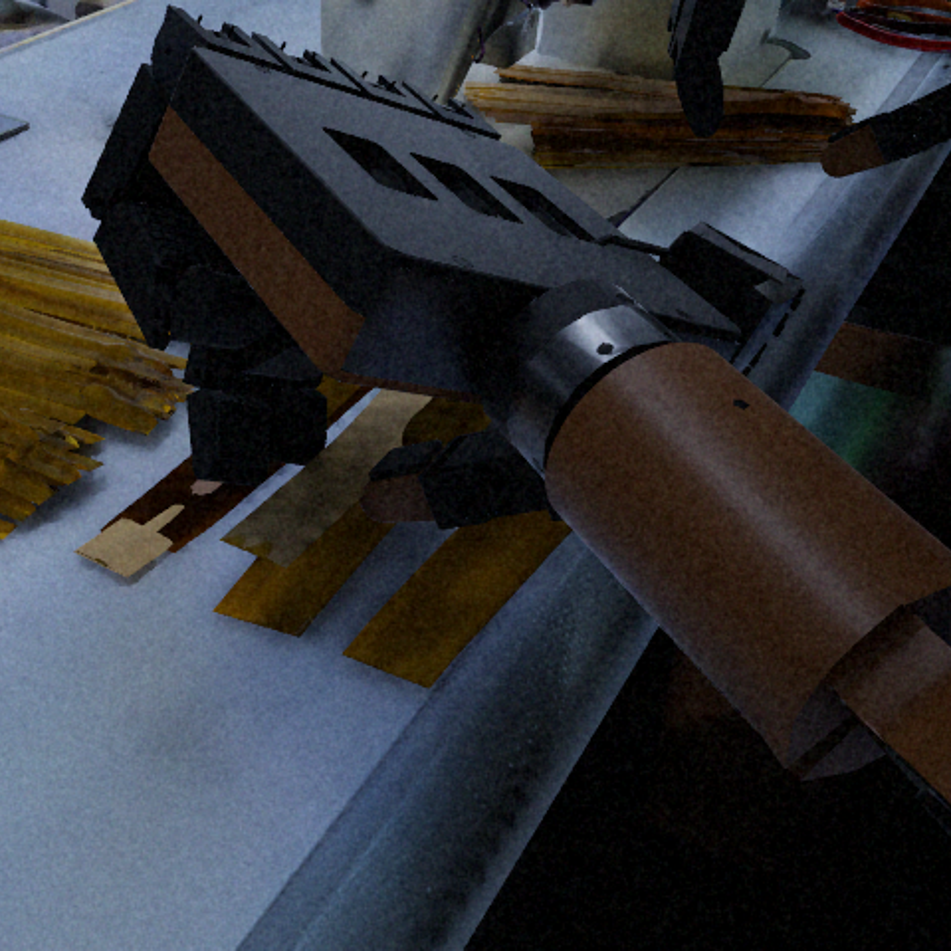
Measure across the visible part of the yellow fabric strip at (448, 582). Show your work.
Physical size: about 3.2 cm
Opposite edges: (426, 562), (489, 619)
Apparent size = sqrt((489 - 426)^2 + (619 - 562)^2) = 85 px
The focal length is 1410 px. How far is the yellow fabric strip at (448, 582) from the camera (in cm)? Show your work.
Distance = focal length * physical size / apparent size = 1410 * 3.2 / 85 = 53.1 cm
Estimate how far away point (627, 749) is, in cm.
147.7
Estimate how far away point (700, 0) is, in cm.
60.8
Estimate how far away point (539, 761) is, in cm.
45.6
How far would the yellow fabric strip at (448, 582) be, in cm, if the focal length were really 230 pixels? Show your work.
Distance = focal length * physical size / apparent size = 230 * 3.2 / 85 = 8.7 cm
